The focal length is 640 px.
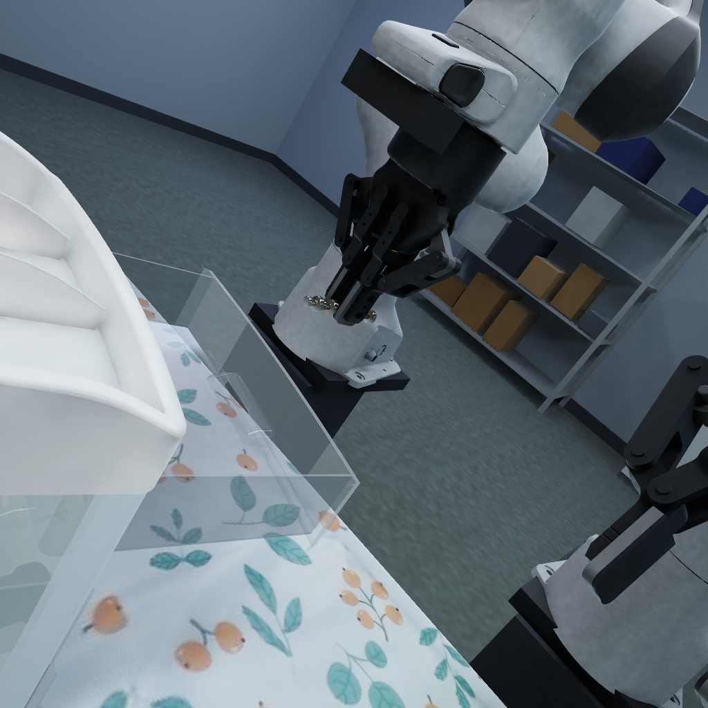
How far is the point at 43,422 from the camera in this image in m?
0.198

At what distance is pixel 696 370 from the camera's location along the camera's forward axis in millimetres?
270

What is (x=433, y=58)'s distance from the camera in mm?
373

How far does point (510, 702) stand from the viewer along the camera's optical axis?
65.8cm

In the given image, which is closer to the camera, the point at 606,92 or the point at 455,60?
the point at 455,60

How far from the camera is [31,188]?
0.358 meters

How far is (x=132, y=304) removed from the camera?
29.3 centimetres

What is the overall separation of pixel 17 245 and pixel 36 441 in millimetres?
155

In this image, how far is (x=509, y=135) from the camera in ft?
1.397

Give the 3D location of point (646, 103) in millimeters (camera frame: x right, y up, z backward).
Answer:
(214, 184, -471)

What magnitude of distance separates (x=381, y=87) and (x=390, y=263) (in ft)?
0.414

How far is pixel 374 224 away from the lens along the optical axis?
486 mm

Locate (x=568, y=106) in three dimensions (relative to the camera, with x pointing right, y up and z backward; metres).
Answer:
(0.170, 0.196, -0.507)

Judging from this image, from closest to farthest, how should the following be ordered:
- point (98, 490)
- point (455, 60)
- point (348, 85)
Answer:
point (98, 490) < point (455, 60) < point (348, 85)

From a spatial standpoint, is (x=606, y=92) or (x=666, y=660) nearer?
(x=606, y=92)

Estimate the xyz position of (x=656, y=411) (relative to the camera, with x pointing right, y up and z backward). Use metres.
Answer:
(0.125, -0.024, -0.266)

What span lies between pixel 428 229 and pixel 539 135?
38.3 cm

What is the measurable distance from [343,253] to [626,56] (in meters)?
0.250

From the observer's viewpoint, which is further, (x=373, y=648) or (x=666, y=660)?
(x=666, y=660)

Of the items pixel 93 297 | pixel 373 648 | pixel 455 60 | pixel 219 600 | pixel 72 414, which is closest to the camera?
pixel 72 414

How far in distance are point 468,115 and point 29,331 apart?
0.942 feet

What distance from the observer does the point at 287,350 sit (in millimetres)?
860

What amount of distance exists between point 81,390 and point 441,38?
0.321 m
